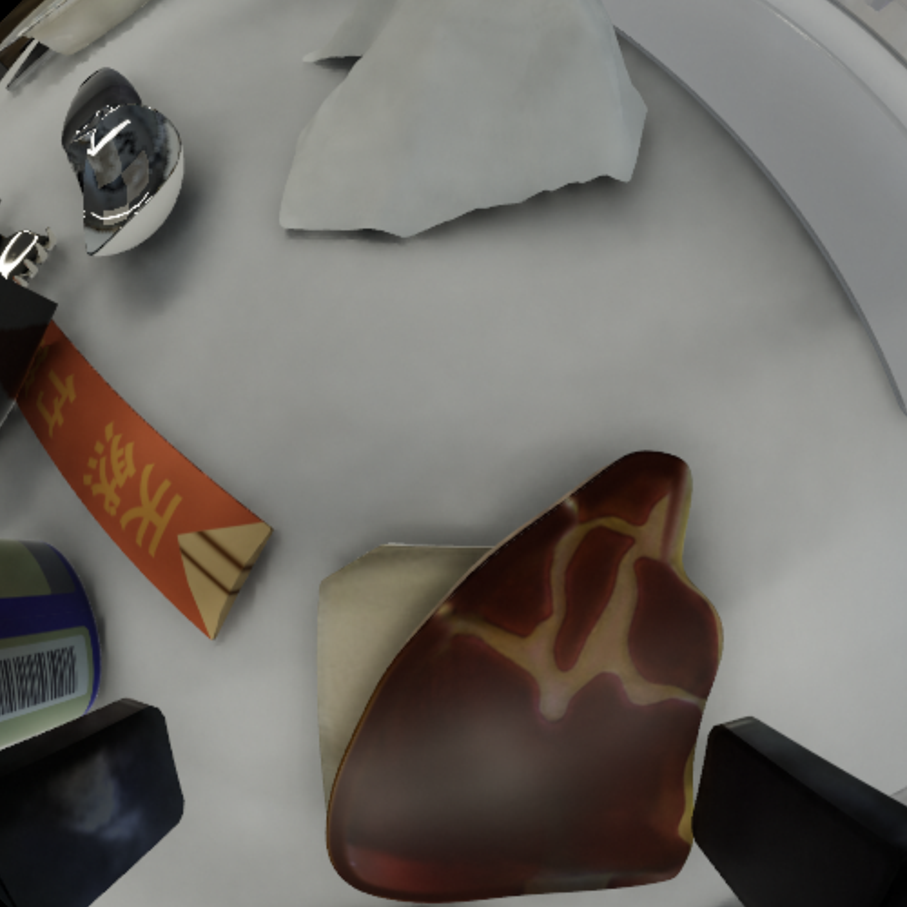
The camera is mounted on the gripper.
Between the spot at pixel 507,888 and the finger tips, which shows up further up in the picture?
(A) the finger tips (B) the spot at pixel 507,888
A
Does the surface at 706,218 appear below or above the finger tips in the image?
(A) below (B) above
B
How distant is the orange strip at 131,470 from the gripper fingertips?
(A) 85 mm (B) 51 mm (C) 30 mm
A
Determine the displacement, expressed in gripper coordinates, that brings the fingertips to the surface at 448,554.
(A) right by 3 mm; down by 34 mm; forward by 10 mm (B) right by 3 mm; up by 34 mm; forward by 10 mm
B
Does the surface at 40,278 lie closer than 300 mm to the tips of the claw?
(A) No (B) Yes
B
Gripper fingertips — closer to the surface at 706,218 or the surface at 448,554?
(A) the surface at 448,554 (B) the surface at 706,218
A
